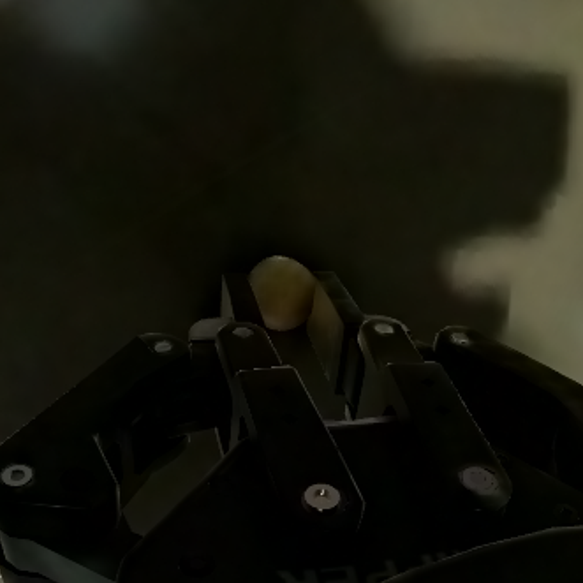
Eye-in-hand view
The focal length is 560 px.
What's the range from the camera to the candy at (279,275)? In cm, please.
16.6 centimetres, roughly.
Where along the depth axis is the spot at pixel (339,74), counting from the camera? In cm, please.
The spot at pixel (339,74) sits about 15.3 centimetres away.
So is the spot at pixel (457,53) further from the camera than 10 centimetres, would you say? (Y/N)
Y
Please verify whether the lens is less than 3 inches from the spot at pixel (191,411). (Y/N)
N
